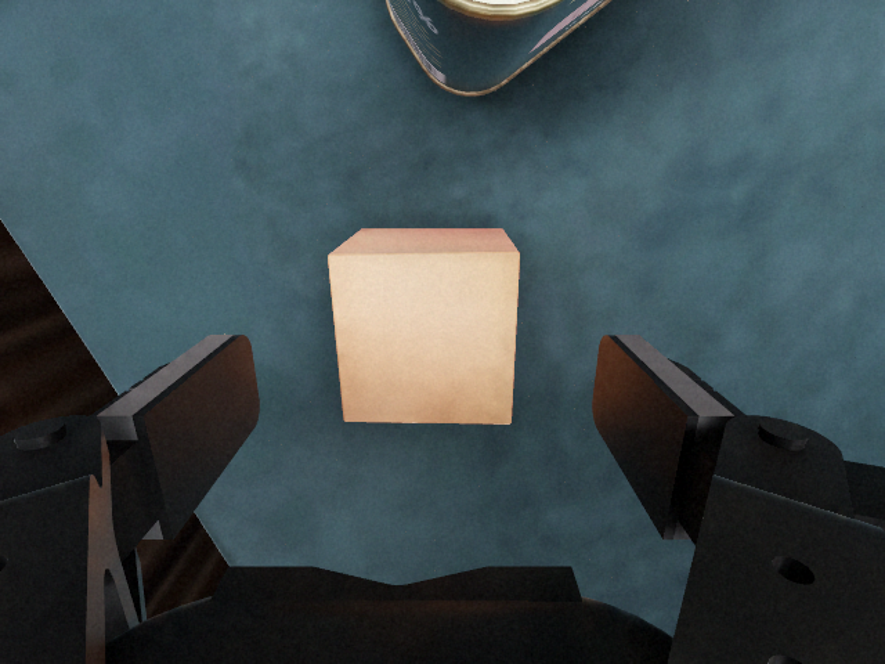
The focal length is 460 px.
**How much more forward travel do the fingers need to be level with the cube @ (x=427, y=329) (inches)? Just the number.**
0.9

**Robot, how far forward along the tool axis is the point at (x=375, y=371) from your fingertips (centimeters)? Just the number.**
2.3

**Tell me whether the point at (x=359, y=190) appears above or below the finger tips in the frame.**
above

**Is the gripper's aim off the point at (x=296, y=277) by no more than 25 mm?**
no

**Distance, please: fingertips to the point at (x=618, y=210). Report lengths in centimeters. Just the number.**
10.2

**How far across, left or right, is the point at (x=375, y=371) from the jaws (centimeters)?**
1.5 to the left

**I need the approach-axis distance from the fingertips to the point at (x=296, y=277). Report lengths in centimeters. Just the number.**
7.3

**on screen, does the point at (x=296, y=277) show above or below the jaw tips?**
above

